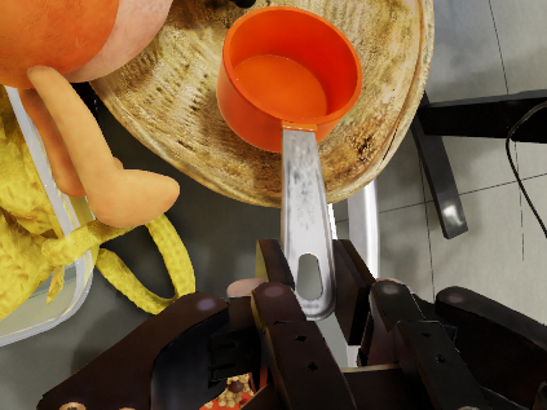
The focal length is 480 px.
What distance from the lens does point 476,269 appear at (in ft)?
4.096

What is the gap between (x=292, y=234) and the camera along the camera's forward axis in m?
0.166

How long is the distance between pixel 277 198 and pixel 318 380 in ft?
0.407

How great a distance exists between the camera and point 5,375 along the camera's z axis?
27.7 cm

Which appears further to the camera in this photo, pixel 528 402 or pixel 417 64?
pixel 417 64

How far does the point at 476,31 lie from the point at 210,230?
1.143 m

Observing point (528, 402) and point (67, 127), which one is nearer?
point (528, 402)

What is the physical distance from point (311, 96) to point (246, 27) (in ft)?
0.154

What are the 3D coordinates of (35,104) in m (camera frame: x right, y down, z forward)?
(-0.100, -0.044, 0.184)

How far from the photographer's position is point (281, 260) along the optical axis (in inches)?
5.92

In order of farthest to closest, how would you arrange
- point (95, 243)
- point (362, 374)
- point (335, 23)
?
point (335, 23)
point (95, 243)
point (362, 374)

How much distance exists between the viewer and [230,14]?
25.5 cm

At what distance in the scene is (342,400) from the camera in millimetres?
81

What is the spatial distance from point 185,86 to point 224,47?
2.58 inches

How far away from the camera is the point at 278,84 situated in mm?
225

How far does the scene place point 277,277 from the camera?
140 mm

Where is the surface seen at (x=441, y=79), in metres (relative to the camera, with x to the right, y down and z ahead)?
(0.432, -0.315, 1.154)

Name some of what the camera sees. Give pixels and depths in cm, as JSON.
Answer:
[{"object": "red measuring cup", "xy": [272, 88], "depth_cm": 22.3}]
